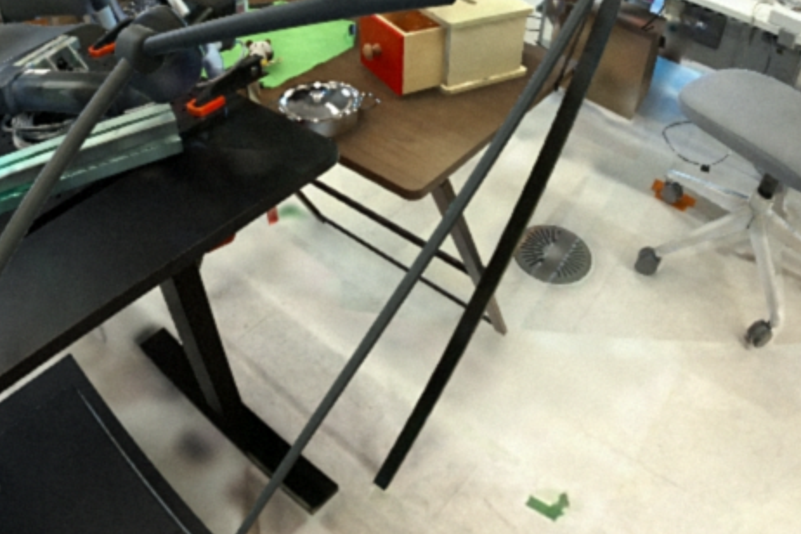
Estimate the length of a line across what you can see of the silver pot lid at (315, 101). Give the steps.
Real size ≈ 9.7 cm
Endpoints: (277, 101), (354, 101)
Size in the image = 354 − 277 = 77 px
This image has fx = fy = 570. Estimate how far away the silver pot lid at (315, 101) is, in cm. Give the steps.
Distance = focal length × real size ÷ size in the image = 570 × 9.7 ÷ 77 = 71.8 cm
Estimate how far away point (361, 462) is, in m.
1.085
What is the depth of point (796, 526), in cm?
85.6
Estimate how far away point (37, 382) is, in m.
1.026
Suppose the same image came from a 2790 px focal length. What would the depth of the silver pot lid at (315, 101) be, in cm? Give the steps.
Distance = focal length × real size ÷ size in the image = 2790 × 9.7 ÷ 77 = 351.5 cm
